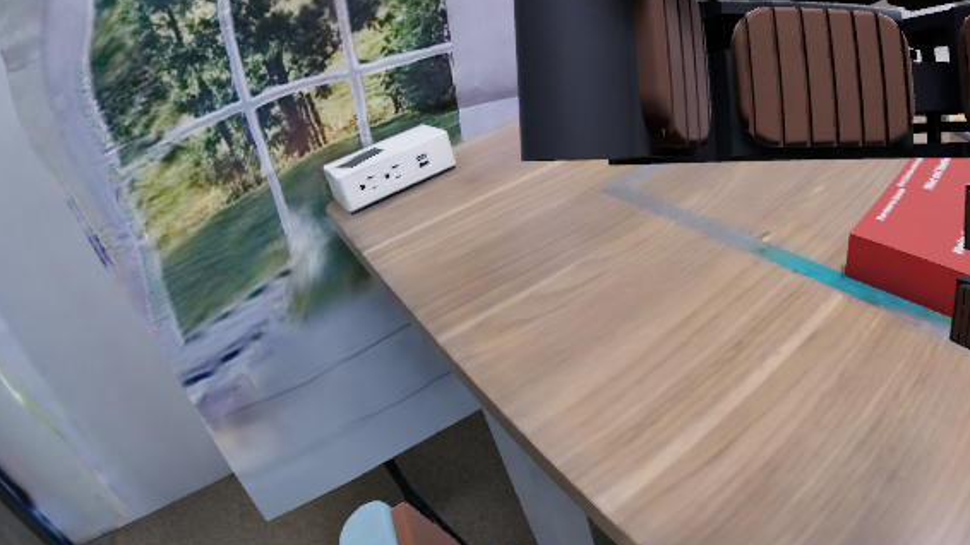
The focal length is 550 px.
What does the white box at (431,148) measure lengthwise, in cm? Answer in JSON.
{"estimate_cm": 14.7}
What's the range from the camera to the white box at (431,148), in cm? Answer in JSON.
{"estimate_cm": 61.4}
